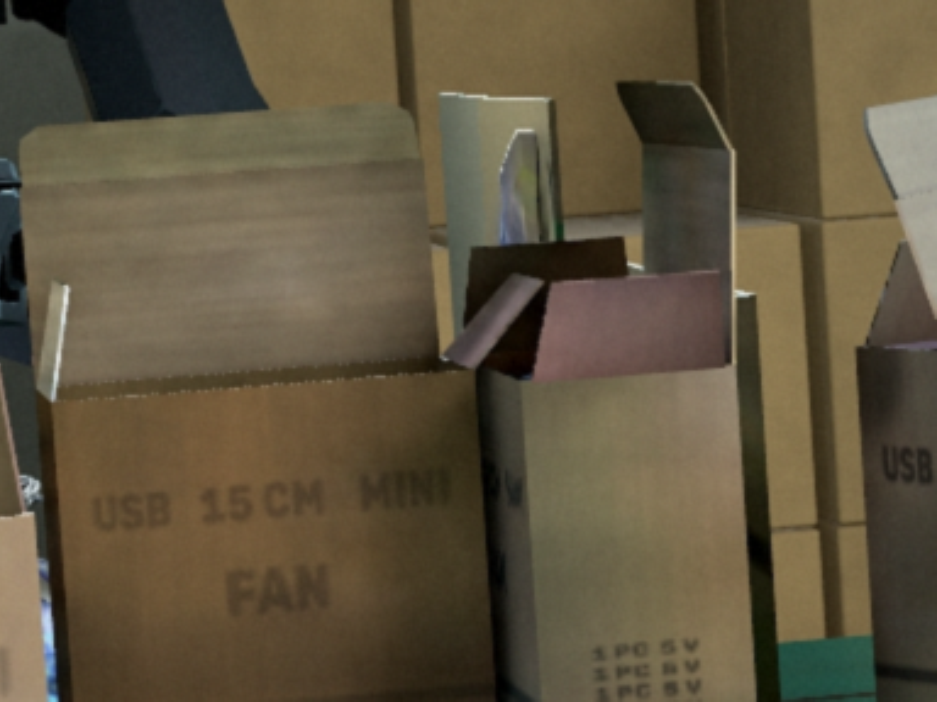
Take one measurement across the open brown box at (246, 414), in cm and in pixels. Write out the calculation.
Real span ~ 19.8 cm
Edges: (39, 428), (475, 399)
Apparent span = sqrt((475 - 39)**2 + (428 - 399)**2) = 437 px
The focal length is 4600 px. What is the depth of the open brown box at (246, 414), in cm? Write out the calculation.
Depth = focal length * real span / apparent span = 4600 * 19.8 / 437 = 208.4 cm
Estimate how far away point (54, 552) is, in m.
2.113
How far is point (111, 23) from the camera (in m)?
2.721
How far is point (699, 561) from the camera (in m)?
2.021
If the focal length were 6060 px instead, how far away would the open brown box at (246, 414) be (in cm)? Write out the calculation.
Depth = focal length * real span / apparent span = 6060 * 19.8 / 437 = 274.6 cm
